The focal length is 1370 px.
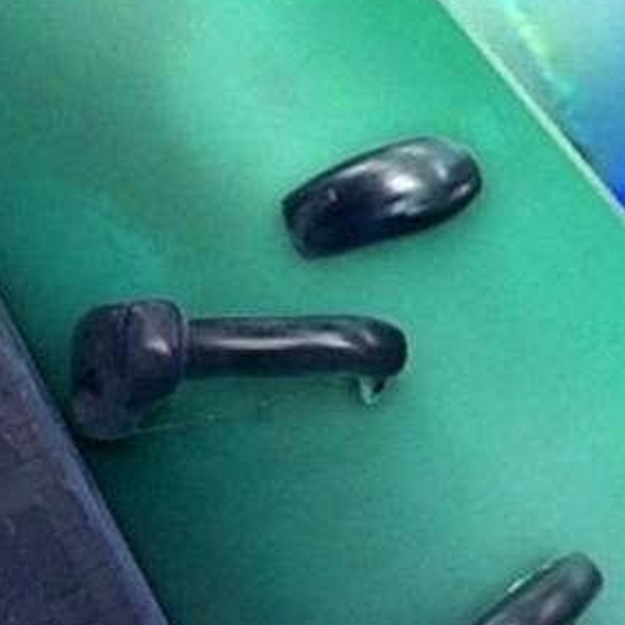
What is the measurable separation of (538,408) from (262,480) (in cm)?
15.4

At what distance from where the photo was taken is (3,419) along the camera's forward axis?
741 mm

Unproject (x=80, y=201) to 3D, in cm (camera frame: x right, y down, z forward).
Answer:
(-13.5, -6.5, 80.3)

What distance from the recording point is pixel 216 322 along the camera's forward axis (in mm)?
698

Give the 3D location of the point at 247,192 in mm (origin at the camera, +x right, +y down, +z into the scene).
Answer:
(-38, -70, 799)

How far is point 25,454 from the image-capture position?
0.733 meters

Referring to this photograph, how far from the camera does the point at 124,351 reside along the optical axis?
680 mm

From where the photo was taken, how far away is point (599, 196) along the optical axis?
2.571ft

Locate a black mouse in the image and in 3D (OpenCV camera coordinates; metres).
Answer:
(384, 201), at (0.039, -0.061, 0.755)

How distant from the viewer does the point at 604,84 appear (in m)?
1.650

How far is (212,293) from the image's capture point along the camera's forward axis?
0.777m

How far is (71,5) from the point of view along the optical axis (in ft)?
2.799

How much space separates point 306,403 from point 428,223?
12.3 centimetres

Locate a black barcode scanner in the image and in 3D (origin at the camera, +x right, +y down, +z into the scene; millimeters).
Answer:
[152,335], at (-79, 12, 678)
